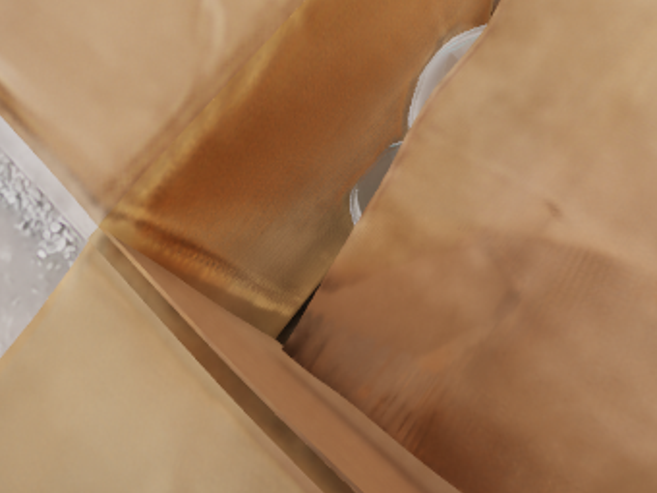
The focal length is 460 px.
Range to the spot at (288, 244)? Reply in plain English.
That's 22.9 cm.
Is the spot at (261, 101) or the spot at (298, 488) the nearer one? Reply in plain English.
That would be the spot at (298, 488).
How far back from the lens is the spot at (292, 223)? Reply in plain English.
The spot at (292, 223) sits about 21.7 cm away.
